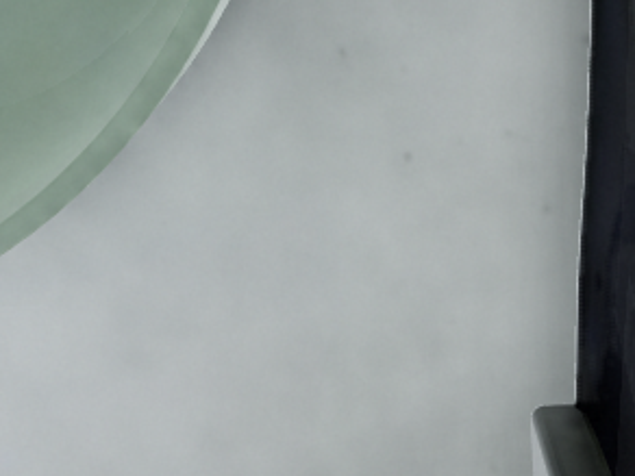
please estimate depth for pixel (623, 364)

6.0 inches

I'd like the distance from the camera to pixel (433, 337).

7.8 inches

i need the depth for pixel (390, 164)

7.7 inches

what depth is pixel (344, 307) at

7.9 inches

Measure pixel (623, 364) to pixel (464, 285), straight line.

1.9 inches

